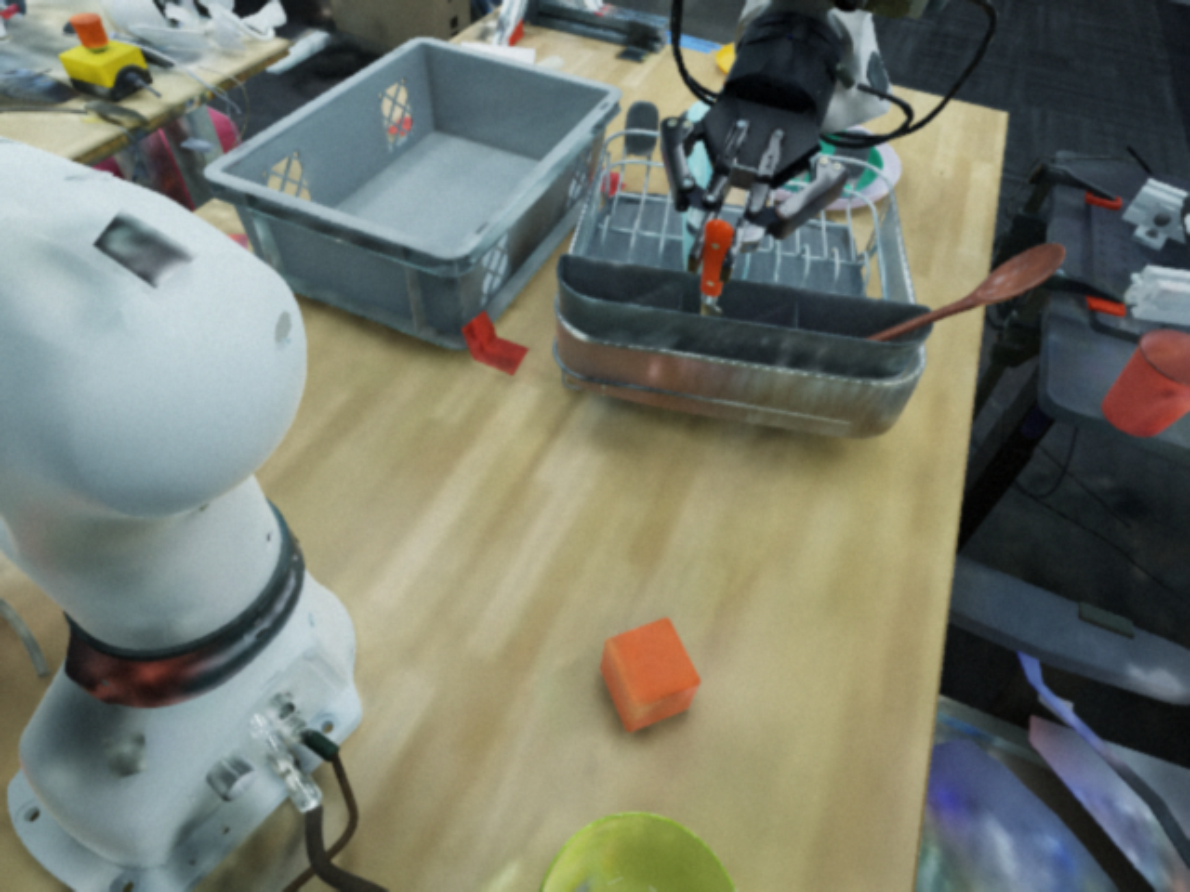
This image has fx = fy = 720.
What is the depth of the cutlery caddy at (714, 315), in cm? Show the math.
True size ≈ 28.5 cm
Edges: (558, 293), (922, 346)
Size in pixels = √((922 - 558)² + (346 - 293)²) = 368 px
Distance = focal length · true size / size in pixels = 720 · 28.5 / 368 = 55.8 cm
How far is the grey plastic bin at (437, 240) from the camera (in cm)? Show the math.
True size ≈ 34.0 cm
Edges: (275, 123), (570, 231)
Size in pixels = √((570 - 275)² + (231 - 123)²) = 314 px
Distance = focal length · true size / size in pixels = 720 · 34.0 / 314 = 78.0 cm
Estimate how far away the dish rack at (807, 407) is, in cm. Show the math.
True size ≈ 30.1 cm
Edges: (552, 344), (912, 395)
Size in pixels = √((912 - 552)² + (395 - 344)²) = 364 px
Distance = focal length · true size / size in pixels = 720 · 30.1 / 364 = 59.5 cm
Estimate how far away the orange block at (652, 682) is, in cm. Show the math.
True size ≈ 6.8 cm
Edges: (632, 630), (667, 717)
Size in pixels = √((667 - 632)² + (717 - 630)²) = 94 px
Distance = focal length · true size / size in pixels = 720 · 6.8 / 94 = 52.1 cm
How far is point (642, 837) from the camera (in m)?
0.436
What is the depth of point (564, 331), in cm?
60.1
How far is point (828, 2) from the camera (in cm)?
45.8
